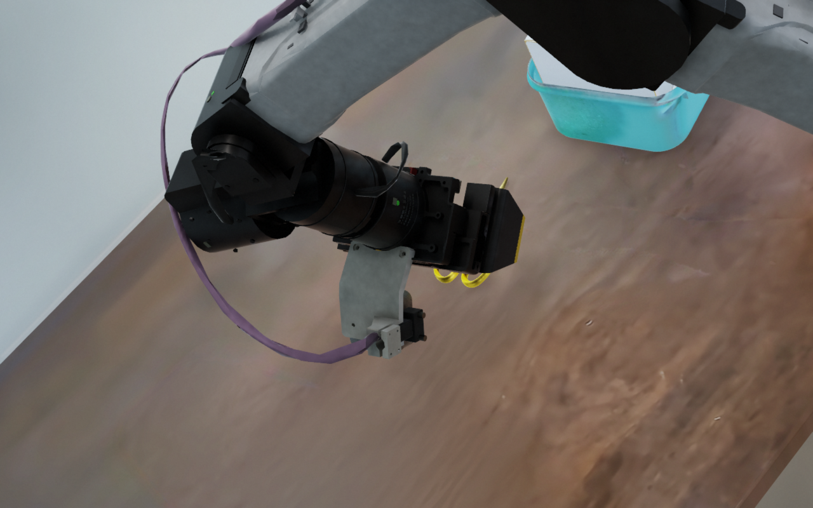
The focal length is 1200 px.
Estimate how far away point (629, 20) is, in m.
0.545
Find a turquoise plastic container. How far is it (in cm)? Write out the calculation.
Pixel: (668, 116)
Edge pixels: (540, 95), (692, 125)
Span in the image = sqrt((692 - 540)^2 + (125 - 95)^2) = 155 px
True span: about 11.8 cm
Depth = focal length * true span / span in the image = 1200 * 11.8 / 155 = 91.4 cm
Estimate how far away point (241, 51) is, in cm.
70.5
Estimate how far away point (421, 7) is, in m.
0.594
